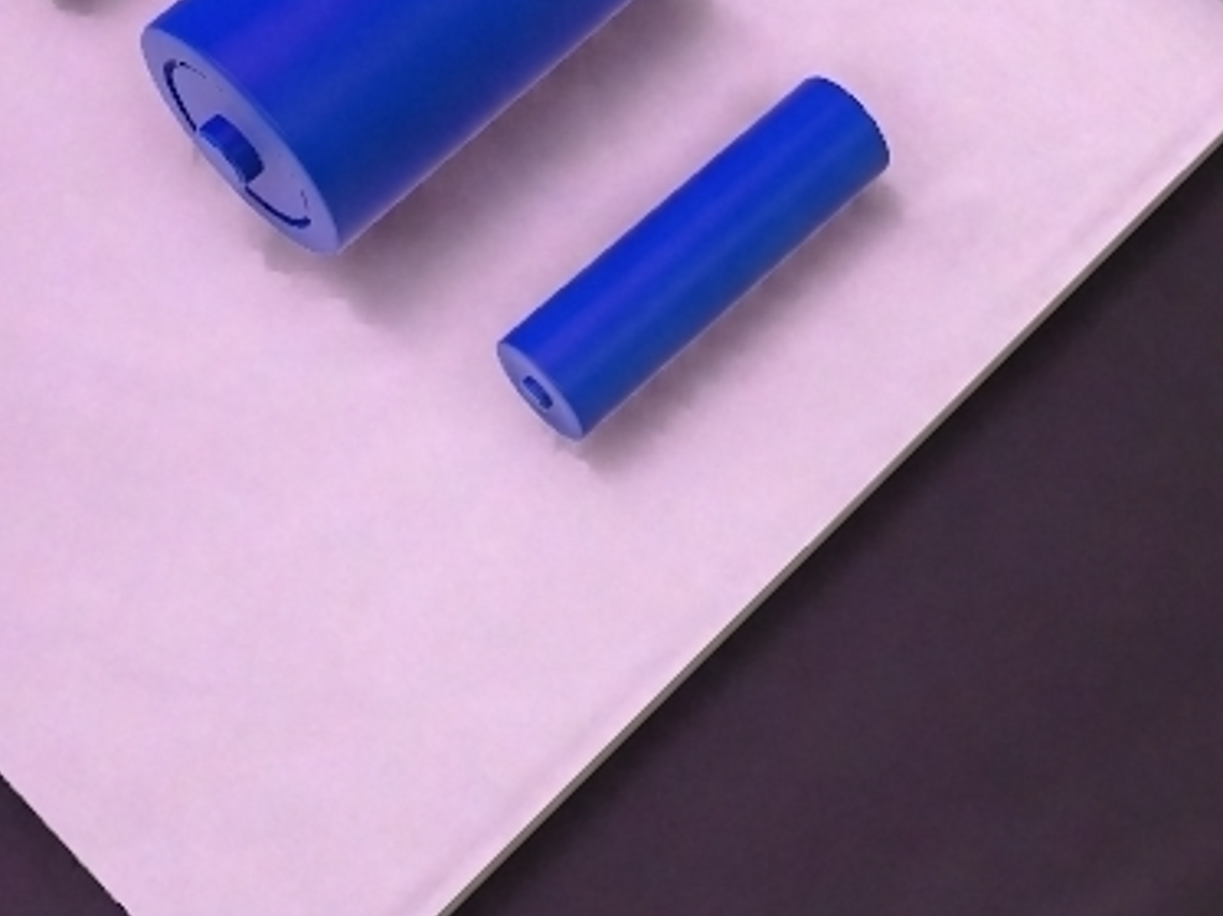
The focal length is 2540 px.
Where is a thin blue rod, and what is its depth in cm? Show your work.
Pixel: (551, 358)
Edges: (526, 402), (861, 105)
Span in pixels = sqrt((861 - 526)^2 + (402 - 105)^2) = 448 px
True span ≈ 5.1 cm
Distance = focal length * true span / span in pixels = 2540 * 5.1 / 448 = 28.9 cm
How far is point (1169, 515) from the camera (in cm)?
29.5
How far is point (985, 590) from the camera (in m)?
0.289
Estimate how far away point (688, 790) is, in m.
0.276
